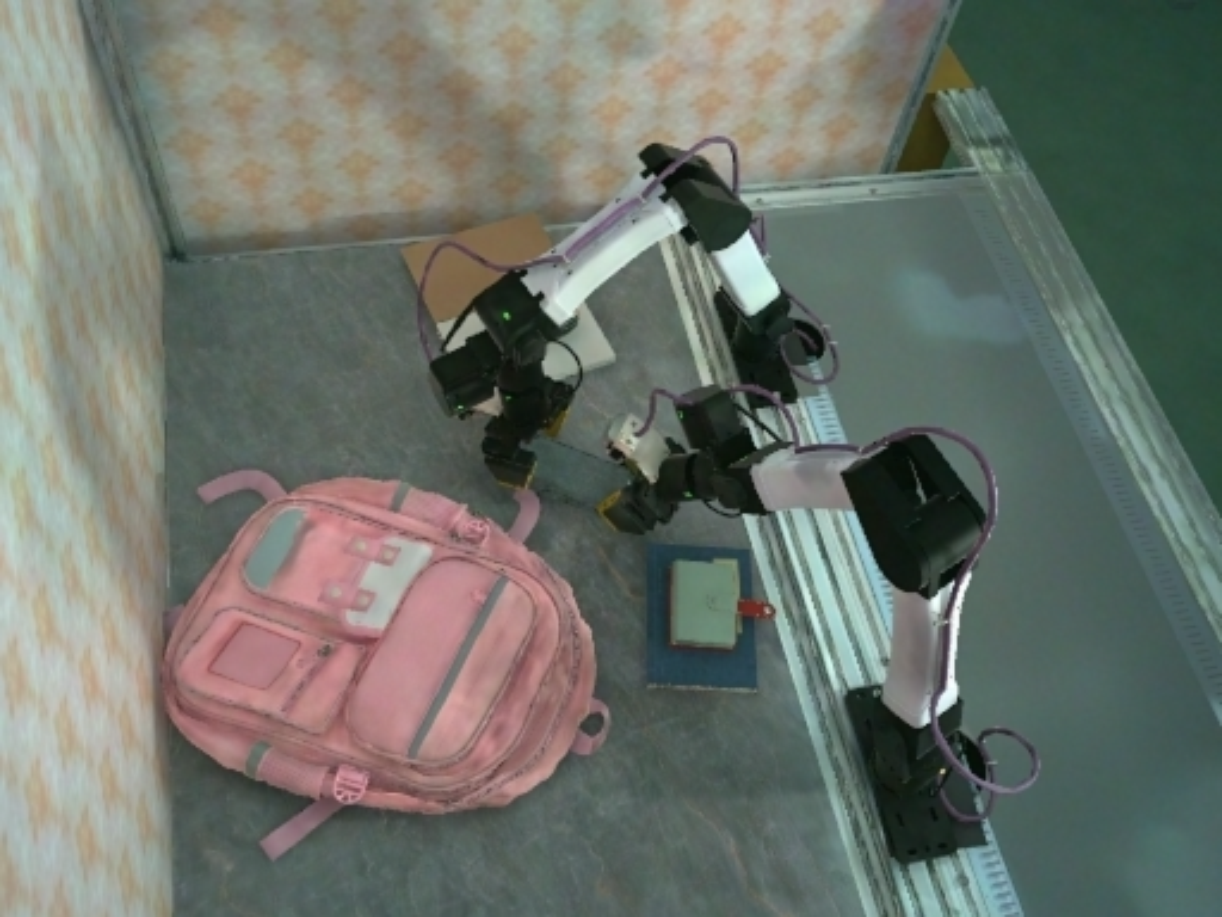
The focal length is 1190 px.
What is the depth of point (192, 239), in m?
1.696
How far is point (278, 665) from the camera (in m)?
1.280
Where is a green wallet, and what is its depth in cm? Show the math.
Position in the image: (698, 619)
Opposite edges: (671, 605), (737, 605)
Size in the image = 737 − 671 = 66 px
Real size ≈ 7.8 cm
Depth = focal length × real size ÷ size in the image = 1190 × 7.8 ÷ 66 = 140.6 cm
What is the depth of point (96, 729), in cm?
102.6
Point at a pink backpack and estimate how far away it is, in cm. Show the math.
Position in the image: (306, 636)
Opposite edges: (164, 687), (572, 589)
Size in the image = √((572 − 164)² + (687 − 589)²) = 420 px
Real size ≈ 45.3 cm
Depth = focal length × real size ÷ size in the image = 1190 × 45.3 ÷ 420 = 128.3 cm
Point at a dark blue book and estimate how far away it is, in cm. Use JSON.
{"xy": [733, 667], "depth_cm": 137.7}
